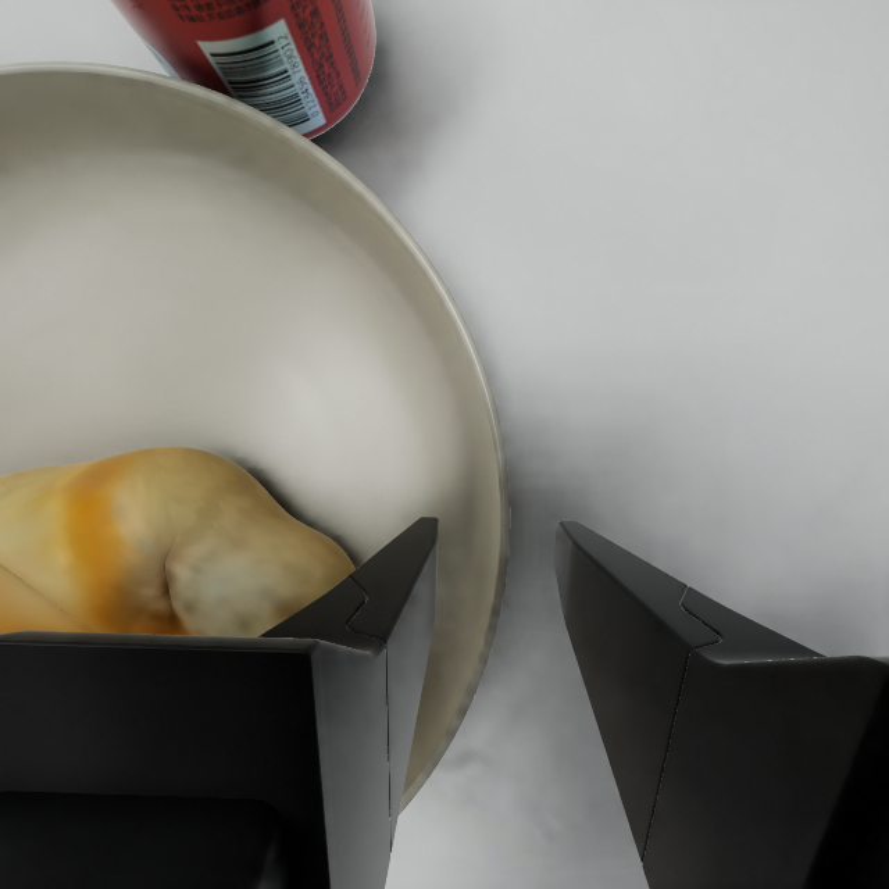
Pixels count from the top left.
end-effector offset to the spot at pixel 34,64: Left by 10 cm, then up by 10 cm, then forward by 3 cm.
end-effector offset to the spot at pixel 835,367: Right by 10 cm, then up by 3 cm, then forward by 5 cm.
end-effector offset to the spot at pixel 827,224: Right by 10 cm, then up by 7 cm, then forward by 6 cm.
